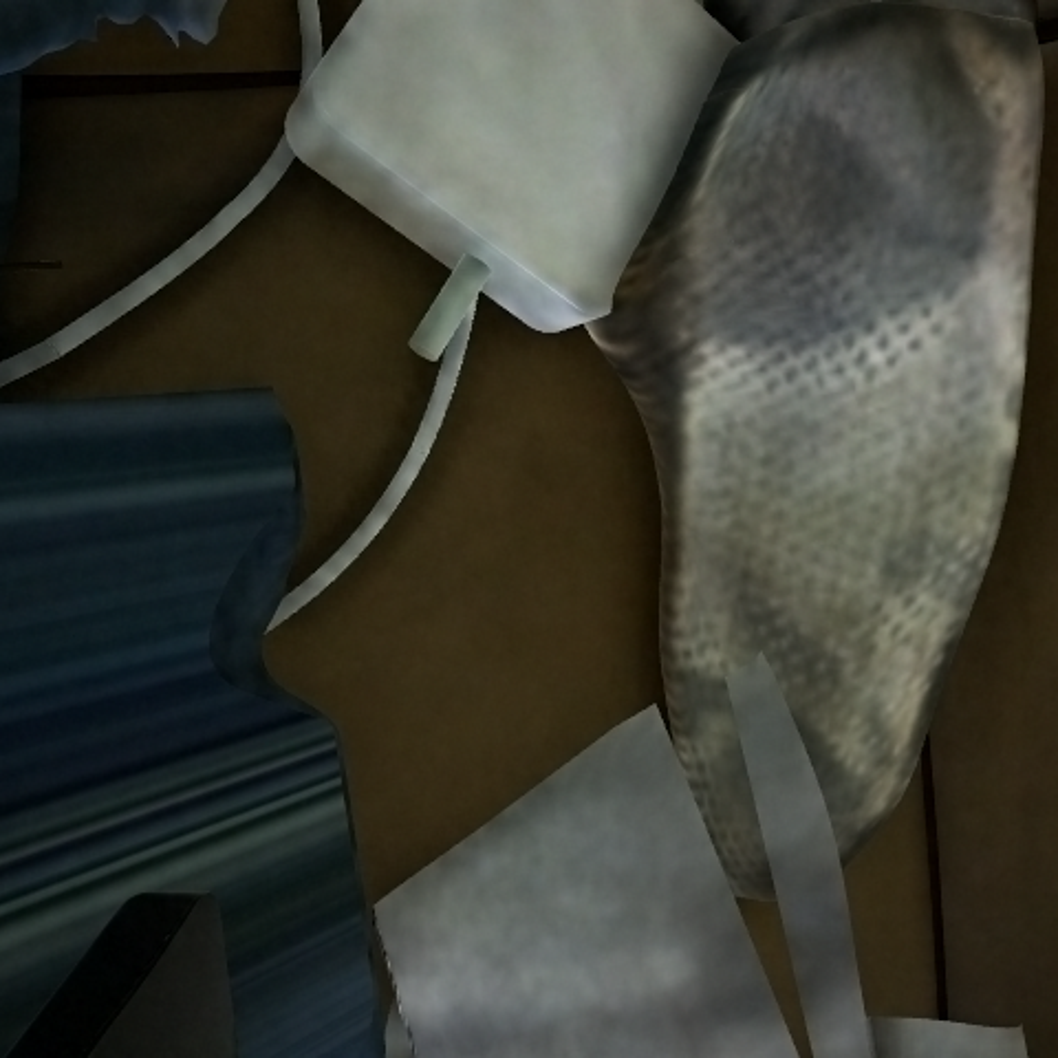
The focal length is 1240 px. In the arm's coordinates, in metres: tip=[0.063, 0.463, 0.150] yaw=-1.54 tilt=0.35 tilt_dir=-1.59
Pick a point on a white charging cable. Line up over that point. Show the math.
White charging cable: pixel (67, 338)
Where the gripper would land: (441, 470)
Gap right in the picture ≈ -0.071 m
Gap up in the picture ≈ 0.037 m
Picture right, in the arm's axes = (cos(yaw), sin(yaw)) = (cos(-1.54), sin(-1.54)) = (0.031, -1.000)
Picture up, in the arm's axes = (-sin(yaw), cos(yaw)) = (1.000, 0.031)
Move = gap right × picture right + gap up × picture up = -0.071 × (0.031, -1.000) + 0.037 × (1.000, 0.031) = (0.035, 0.072) m
Target = tip + move = (0.063, 0.463) + (0.035, 0.072) = (0.098, 0.535) m
Length of the move = √(0.035² + 0.072²) = 0.080 m
Lined up before moving (within 0.02 m)? 0.080 ≥ 0.02, so no
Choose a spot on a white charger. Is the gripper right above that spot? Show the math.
White charger: pixel (486, 115)
Where the gripper would land: (441, 470)
Gap right in the picture ≈ 0.008 m
Gap up in the picture ≈ 0.077 m
Picture right, in the arm's axes = (cos(yaw), sin(yaw)) = (cos(-1.54), sin(-1.54)) = (0.031, -1.000)
Picture up, in the arm's axes = (-sin(yaw), cos(yaw)) = (1.000, 0.031)
Move = gap right × picture right + gap up × picture up = 0.008 × (0.031, -1.000) + 0.077 × (1.000, 0.031) = (0.077, -0.006) m
Target = tip + move = (0.063, 0.463) + (0.077, -0.006) = (0.140, 0.457) m
Length of the move = √(0.077² + (-0.006)²) = 0.077 m
Lined up (within 0.02 m)? 0.077 ≥ 0.02, so no
